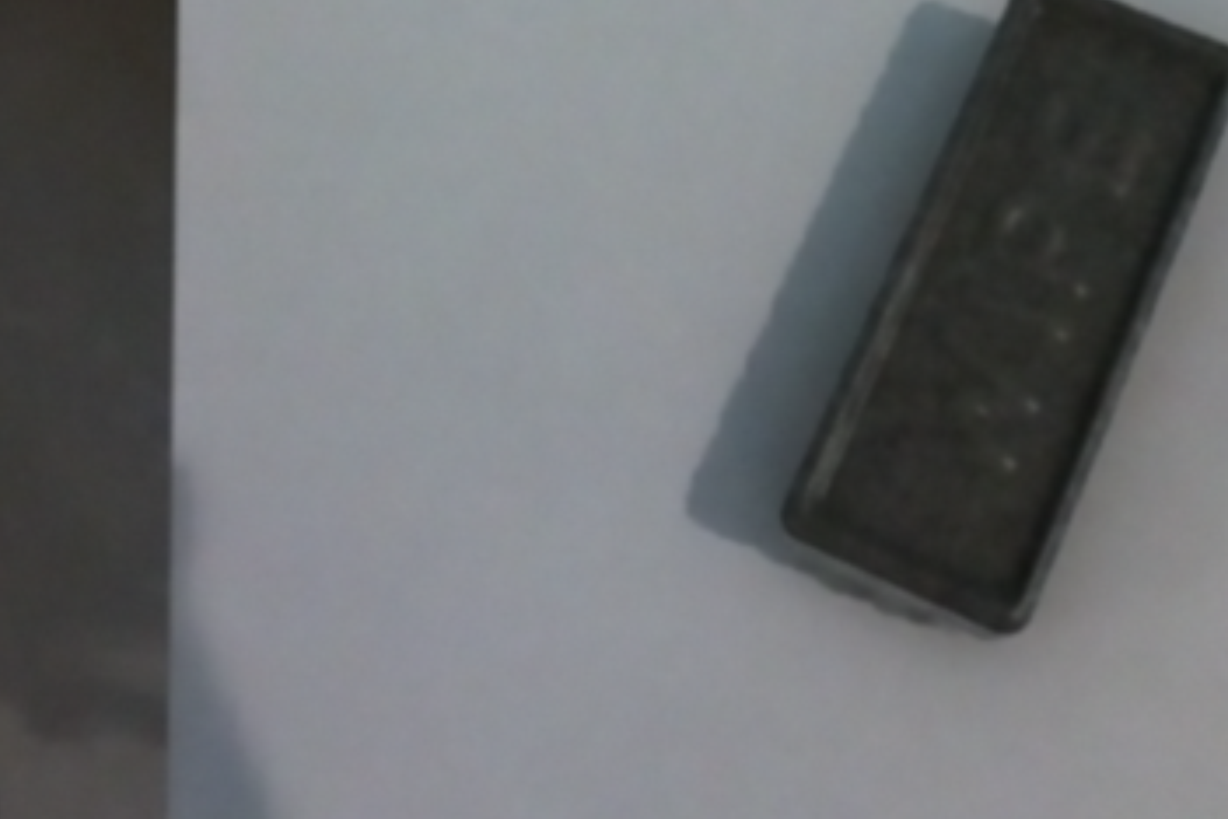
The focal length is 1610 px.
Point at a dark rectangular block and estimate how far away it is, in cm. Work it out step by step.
Pixel: (939, 498)
Endpoints: (892, 598), (1133, 7)
Apparent size = √((1133 - 892)² + (598 - 7)²) = 638 px
Physical size ≈ 12.7 cm
Depth = focal length × physical size / apparent size = 1610 × 12.7 / 638 = 32.0 cm
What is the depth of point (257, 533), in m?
0.329
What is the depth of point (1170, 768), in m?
0.310
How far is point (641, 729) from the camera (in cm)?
31.5
